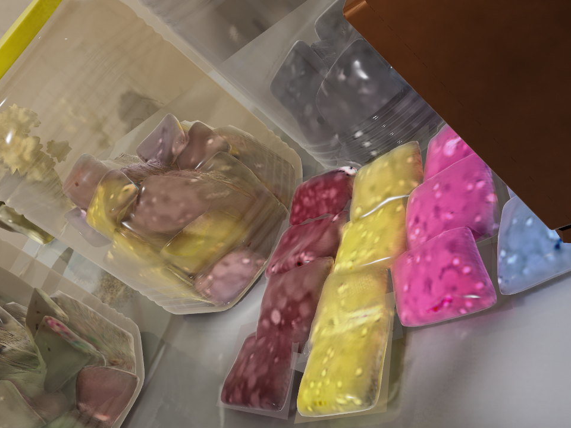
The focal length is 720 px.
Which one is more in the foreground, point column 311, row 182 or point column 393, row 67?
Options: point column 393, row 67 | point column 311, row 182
point column 393, row 67
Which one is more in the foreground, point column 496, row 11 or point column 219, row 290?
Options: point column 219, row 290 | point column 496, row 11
point column 496, row 11
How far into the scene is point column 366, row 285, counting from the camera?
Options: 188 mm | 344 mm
344 mm
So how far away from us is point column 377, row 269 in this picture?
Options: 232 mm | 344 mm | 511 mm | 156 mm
344 mm
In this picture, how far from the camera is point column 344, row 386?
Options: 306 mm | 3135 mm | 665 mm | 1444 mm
306 mm
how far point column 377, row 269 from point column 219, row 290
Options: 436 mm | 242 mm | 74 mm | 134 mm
134 mm
